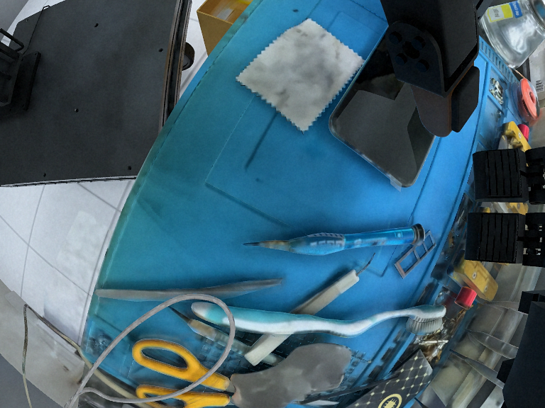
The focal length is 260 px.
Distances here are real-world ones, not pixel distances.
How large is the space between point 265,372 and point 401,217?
0.144m

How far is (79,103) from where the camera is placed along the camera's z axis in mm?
416

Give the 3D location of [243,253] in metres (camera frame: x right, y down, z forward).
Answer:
(-0.018, 0.030, 0.154)

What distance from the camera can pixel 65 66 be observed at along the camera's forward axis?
0.405 meters

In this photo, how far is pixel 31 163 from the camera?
1.334 feet

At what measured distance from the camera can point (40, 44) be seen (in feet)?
1.270

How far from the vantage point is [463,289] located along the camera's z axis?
156 mm

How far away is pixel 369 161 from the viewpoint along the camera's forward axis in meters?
0.153

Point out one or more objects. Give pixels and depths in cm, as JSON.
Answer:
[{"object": "greyish-white cleaning cloth", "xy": [294, 66], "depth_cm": 14.9}, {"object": "flat irregular grey sheet", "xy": [306, 373], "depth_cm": 14.7}, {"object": "black mobile phone", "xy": [387, 83], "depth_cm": 15.1}, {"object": "orange-red spool", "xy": [524, 96], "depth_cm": 15.2}, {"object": "thin grey cable", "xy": [72, 401], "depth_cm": 10.4}]

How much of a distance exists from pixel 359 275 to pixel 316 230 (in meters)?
0.045

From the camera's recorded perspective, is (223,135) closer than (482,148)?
Yes

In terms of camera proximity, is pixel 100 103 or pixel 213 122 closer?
pixel 213 122

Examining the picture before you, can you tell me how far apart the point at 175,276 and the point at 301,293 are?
8.2cm

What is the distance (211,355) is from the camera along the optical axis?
155 millimetres

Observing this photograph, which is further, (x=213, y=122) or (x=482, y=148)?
(x=482, y=148)

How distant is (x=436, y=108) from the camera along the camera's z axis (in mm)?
77

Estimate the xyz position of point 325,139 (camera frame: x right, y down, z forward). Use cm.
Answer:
(3.4, -4.1, 15.7)

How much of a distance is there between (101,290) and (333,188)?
0.170 meters
